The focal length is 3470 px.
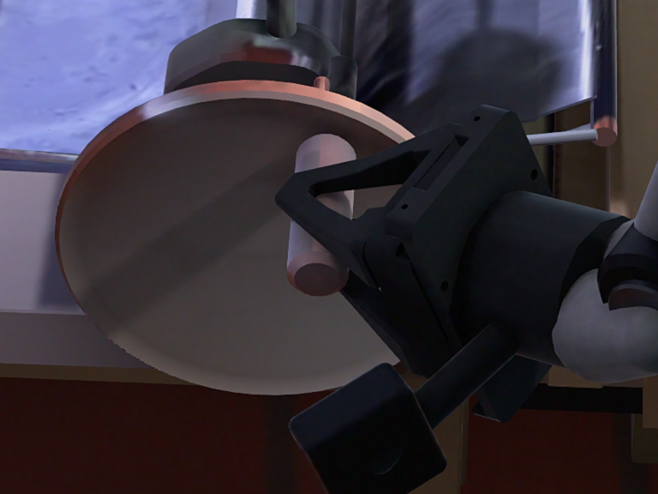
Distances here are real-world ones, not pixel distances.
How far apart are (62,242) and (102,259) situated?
18 mm

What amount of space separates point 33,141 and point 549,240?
314 millimetres

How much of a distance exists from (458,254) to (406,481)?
3.22 inches

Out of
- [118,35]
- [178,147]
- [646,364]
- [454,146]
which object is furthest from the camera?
[118,35]

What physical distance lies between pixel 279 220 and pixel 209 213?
27 mm

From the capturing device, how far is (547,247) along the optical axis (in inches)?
46.96

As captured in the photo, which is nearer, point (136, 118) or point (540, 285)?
point (540, 285)

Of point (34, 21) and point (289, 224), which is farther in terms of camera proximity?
point (34, 21)

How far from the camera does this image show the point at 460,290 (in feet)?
3.981

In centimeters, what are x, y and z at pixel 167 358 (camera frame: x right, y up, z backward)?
(-6.5, -4.5, -140.2)

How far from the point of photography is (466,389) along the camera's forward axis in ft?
3.928

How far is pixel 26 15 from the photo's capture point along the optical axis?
1.494m

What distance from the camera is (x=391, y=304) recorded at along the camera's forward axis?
4.041ft

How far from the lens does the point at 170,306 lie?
138.2 centimetres

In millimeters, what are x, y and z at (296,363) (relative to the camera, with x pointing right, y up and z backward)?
(-13, -47, -1401)

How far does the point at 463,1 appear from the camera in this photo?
1.474 m

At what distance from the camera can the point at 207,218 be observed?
1.348 m

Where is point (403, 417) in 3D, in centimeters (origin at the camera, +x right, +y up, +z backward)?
(2.5, -5.8, -118.1)

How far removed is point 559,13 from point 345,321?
16.8 centimetres

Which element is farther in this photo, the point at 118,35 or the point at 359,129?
the point at 118,35

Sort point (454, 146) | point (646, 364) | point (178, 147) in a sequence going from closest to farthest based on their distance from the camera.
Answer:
1. point (646, 364)
2. point (454, 146)
3. point (178, 147)

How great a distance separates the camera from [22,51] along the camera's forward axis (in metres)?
1.476

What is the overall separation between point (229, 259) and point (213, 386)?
7.1cm
